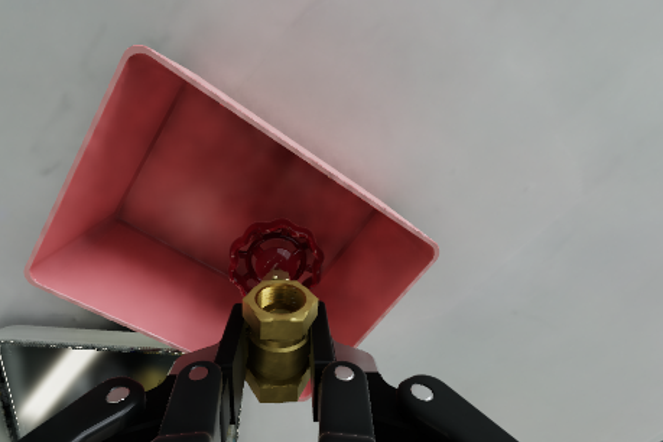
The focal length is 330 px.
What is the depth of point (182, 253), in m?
0.199
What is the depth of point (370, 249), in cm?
18.0
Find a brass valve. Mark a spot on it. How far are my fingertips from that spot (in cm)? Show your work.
Where the fingertips would meet: pixel (279, 324), depth ≈ 13.2 cm
Brass valve: pixel (282, 301), depth ≈ 12.3 cm
Forward = object depth − fingertip depth = 12.3 − 13.2 = -0.9 cm
Right of the fingertips ≈ 0.1 cm
Down from the fingertips ≈ -1.1 cm
Distance = √(forward² + right² + down²) = √((-0.9)² + 0.1² + (-1.1)²) = 1.4 cm
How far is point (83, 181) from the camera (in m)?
0.126
